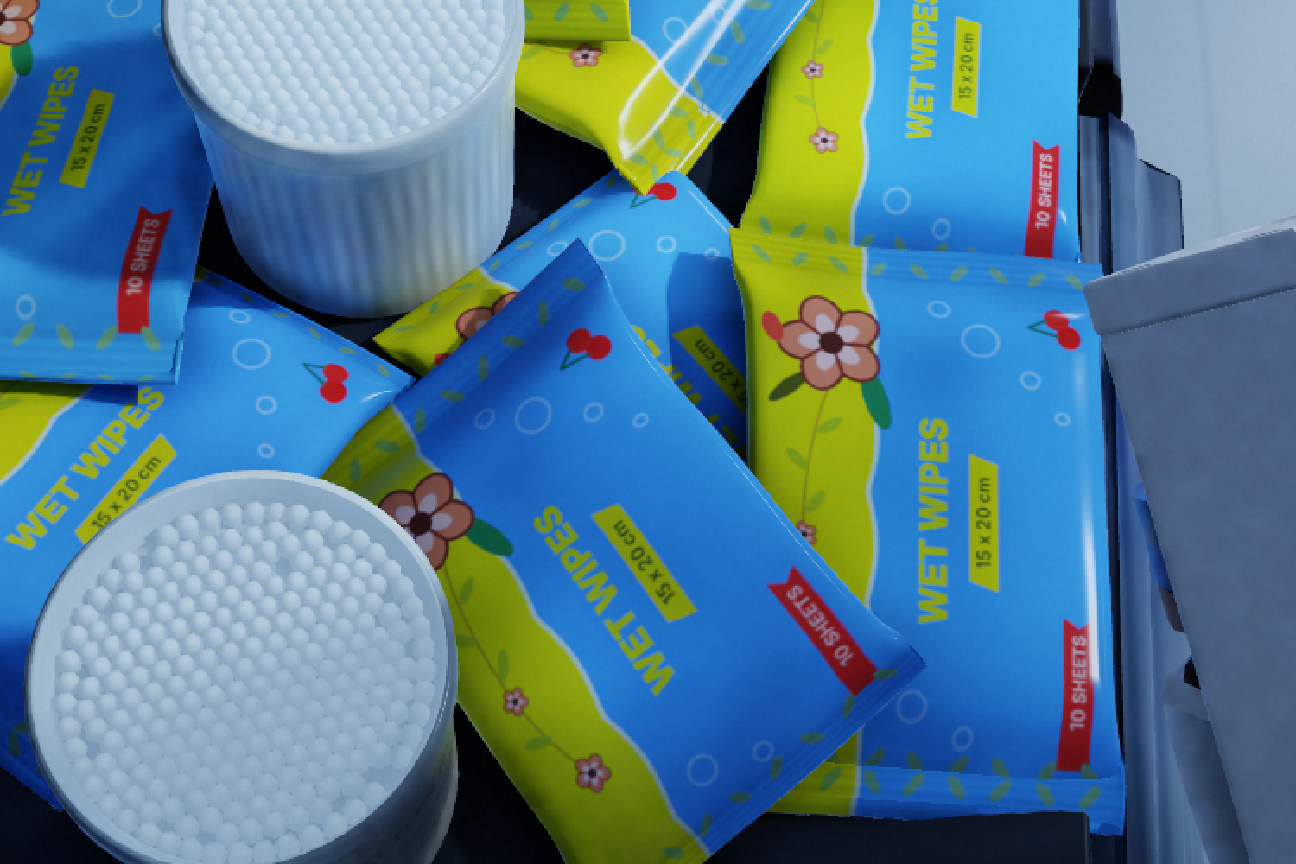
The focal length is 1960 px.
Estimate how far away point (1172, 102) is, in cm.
174.9
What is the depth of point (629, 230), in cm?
47.7
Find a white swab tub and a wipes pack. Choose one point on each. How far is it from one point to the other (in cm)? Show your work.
White swab tub: at (337, 37), depth ≈ 42.0 cm
Wipes pack: at (78, 199), depth ≈ 46.2 cm
Difference in the image plane ≈ 7.5 cm
Depth difference = 46.2 - 42.0 = 4.2 cm
Distance = √(difference in the image plane² + depth difference²) = √(7.5² + 4.2²) = 8.6 cm
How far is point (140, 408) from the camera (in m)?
0.448
